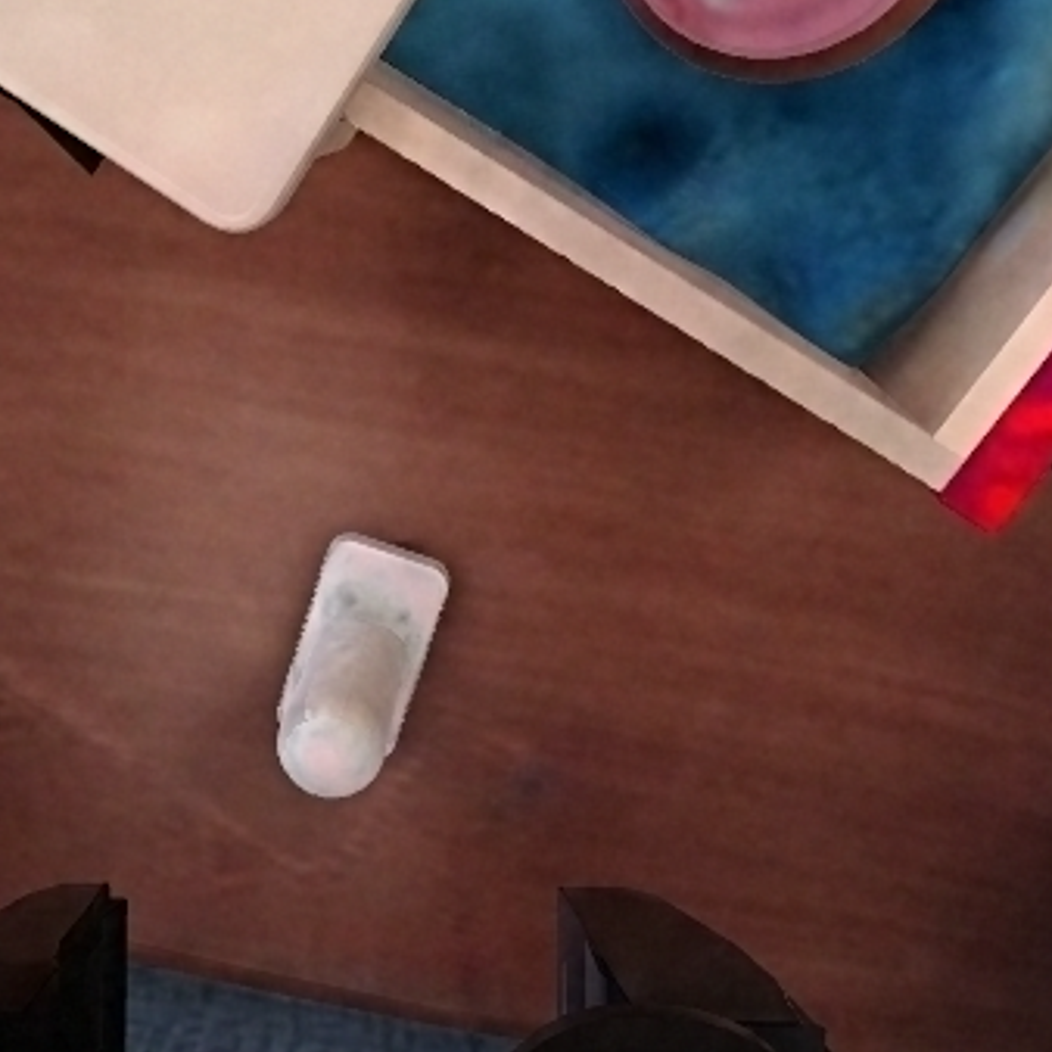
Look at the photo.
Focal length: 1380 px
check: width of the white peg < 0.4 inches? No.
